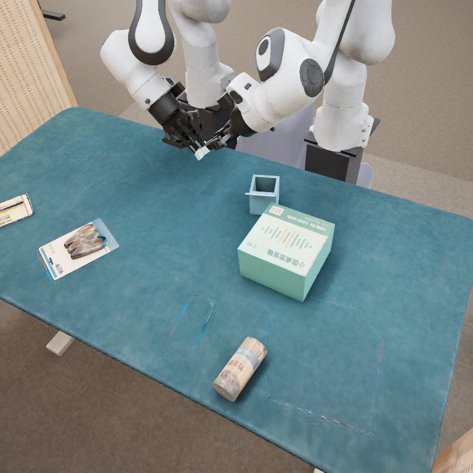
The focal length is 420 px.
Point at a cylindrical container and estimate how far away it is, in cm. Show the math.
Pixel: (238, 362)
Edges: (229, 383), (259, 342)
Size in pixels = √((259 - 229)² + (383 - 342)²) = 51 px
Physical size ≈ 9.9 cm
Depth = focal length · physical size / size in pixels = 420 · 9.9 / 51 = 81.5 cm
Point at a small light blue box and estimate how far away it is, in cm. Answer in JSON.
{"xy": [263, 189], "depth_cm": 113.5}
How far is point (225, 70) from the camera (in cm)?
144.9
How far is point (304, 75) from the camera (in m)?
0.793
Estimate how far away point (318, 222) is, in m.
0.961
